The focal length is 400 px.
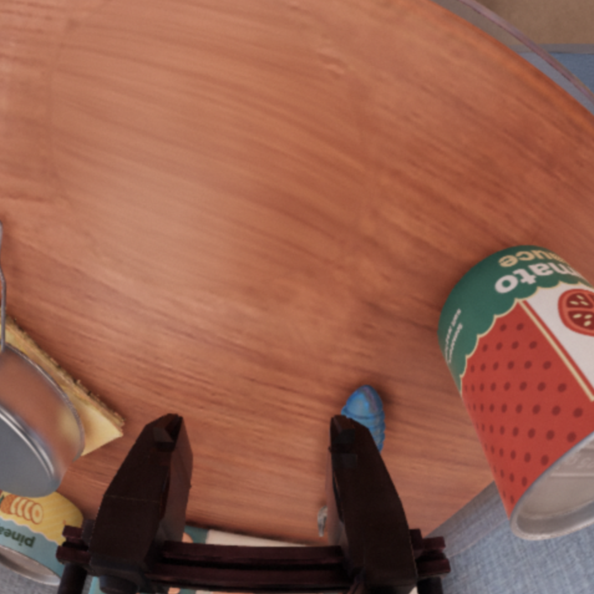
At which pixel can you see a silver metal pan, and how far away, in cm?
(14, 399), 13.1 cm

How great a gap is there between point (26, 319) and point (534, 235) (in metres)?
0.209

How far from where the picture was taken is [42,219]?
0.125 meters

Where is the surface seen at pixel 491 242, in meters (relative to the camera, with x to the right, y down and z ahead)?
(0.070, -0.020, 0.132)

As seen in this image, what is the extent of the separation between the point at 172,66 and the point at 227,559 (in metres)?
0.135

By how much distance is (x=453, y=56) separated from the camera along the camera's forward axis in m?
0.101

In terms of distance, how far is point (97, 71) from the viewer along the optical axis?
0.331 ft

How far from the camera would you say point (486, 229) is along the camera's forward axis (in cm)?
13.0

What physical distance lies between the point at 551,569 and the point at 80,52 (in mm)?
373

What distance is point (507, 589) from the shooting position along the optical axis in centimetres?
21.0

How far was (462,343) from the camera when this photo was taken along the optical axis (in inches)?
4.94

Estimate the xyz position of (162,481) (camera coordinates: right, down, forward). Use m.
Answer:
(-0.034, 0.046, 0.089)

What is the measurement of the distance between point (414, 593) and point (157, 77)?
0.337 meters

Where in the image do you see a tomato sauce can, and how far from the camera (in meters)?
[562, 471], 0.085 meters

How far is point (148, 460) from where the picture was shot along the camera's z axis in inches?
3.70

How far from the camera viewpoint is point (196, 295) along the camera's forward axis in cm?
14.3

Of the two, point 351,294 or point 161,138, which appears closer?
point 161,138

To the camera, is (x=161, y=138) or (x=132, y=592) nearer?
(x=132, y=592)

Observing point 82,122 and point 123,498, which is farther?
point 82,122
